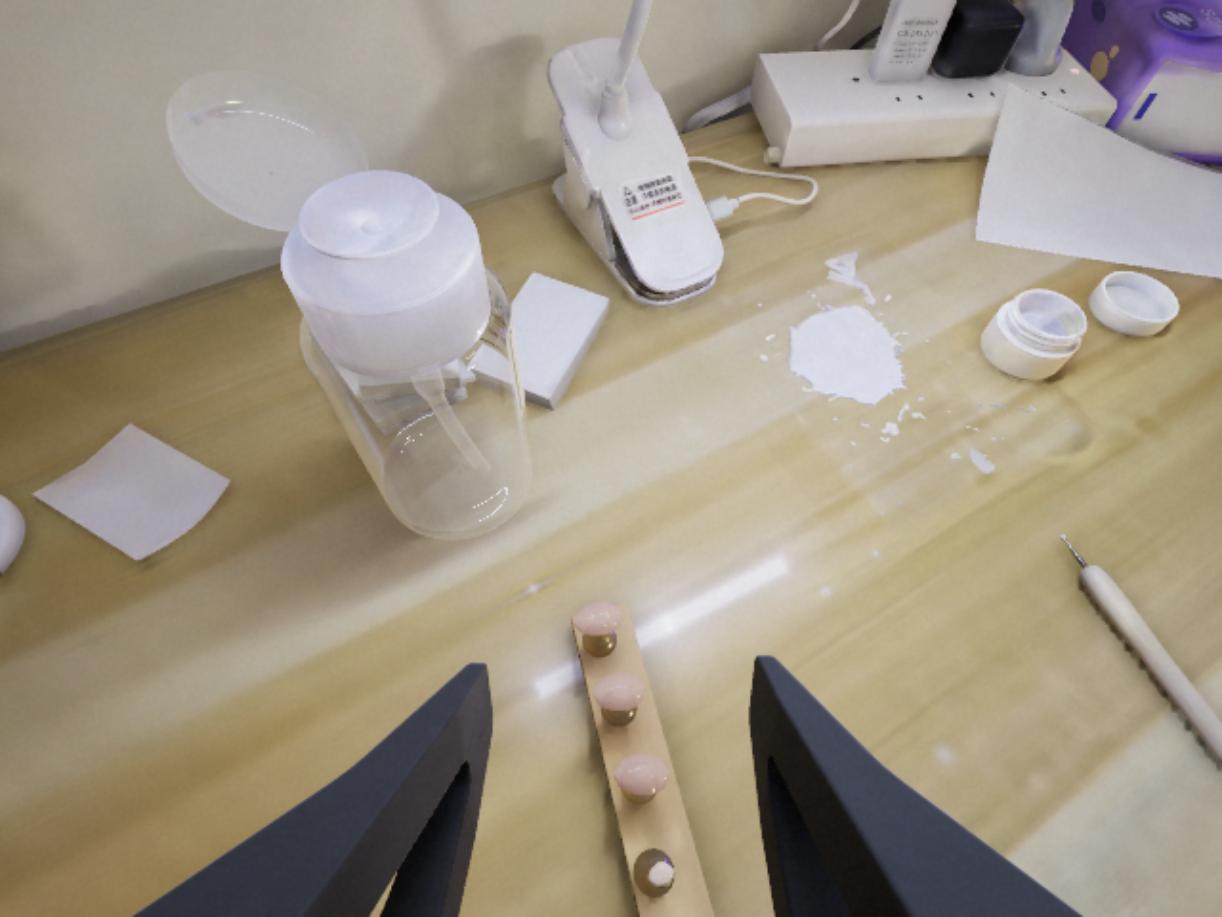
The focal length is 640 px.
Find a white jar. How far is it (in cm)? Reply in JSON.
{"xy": [1024, 329], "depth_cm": 26.6}
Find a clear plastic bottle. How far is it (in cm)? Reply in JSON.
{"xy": [386, 356], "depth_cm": 15.4}
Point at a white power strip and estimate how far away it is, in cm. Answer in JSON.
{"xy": [802, 92], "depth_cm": 34.9}
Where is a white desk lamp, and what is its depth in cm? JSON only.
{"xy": [650, 180], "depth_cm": 29.0}
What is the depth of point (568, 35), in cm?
31.7
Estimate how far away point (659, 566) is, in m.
0.231
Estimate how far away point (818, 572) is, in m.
0.231
